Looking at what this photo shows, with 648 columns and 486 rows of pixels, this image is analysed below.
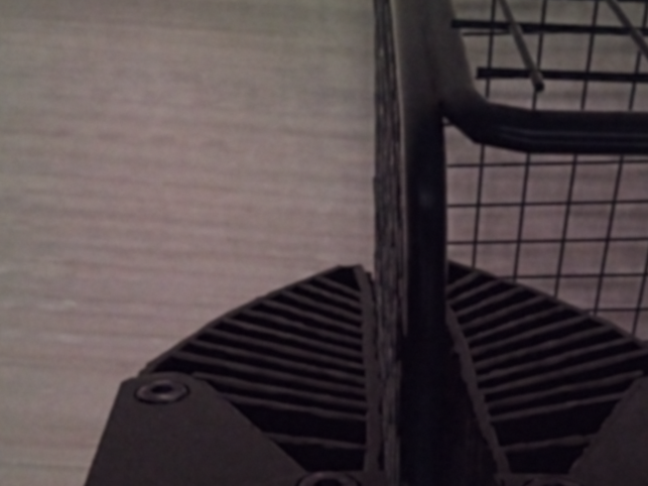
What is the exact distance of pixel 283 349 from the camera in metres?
0.111

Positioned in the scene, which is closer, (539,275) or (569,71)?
(569,71)

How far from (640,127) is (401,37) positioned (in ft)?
0.104

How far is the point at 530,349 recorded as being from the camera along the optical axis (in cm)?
11.0

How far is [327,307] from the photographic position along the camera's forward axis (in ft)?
0.408

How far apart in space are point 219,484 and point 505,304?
2.27 inches

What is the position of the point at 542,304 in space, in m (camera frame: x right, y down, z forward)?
(0.028, 0.008, 0.126)

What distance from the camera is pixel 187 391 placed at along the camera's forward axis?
0.098m

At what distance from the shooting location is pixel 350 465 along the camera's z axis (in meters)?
0.089

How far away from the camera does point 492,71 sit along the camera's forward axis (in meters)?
0.091

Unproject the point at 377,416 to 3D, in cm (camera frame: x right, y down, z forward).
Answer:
(0.5, 1.7, 9.5)

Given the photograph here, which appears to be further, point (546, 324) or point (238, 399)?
point (546, 324)

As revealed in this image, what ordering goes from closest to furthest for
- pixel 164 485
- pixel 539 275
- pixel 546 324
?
1. pixel 164 485
2. pixel 546 324
3. pixel 539 275

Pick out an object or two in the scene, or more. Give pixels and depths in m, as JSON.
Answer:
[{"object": "black wire basket", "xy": [414, 203], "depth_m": 0.093}]

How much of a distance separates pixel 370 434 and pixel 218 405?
0.60 inches

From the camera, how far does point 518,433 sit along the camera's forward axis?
9.5 cm

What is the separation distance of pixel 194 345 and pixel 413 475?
29mm

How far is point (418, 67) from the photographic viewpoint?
10.0 centimetres
